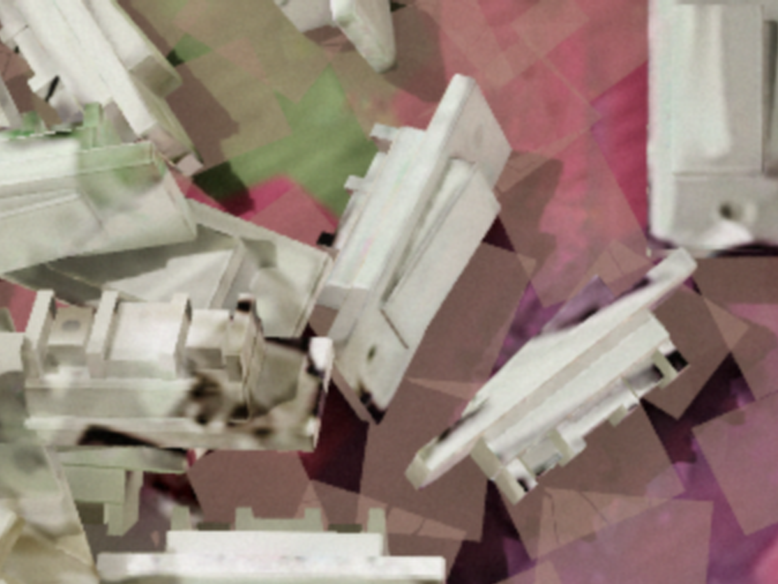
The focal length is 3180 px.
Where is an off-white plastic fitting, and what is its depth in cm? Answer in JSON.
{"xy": [128, 370], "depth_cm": 48.7}
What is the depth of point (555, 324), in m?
0.516
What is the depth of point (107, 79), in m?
0.535
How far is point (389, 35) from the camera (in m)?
0.553
